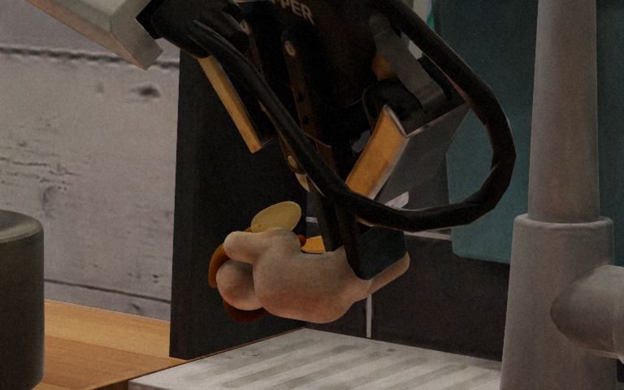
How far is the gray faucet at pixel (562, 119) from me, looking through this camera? Approximately 620 mm
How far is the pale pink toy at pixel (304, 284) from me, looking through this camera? Approximately 626 mm
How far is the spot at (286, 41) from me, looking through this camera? Approximately 564 mm
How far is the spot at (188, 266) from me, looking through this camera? Approximately 731 mm
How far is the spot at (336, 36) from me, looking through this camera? Approximately 549 mm
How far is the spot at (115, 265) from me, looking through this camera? Approximately 823 mm
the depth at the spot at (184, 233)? Approximately 731 mm
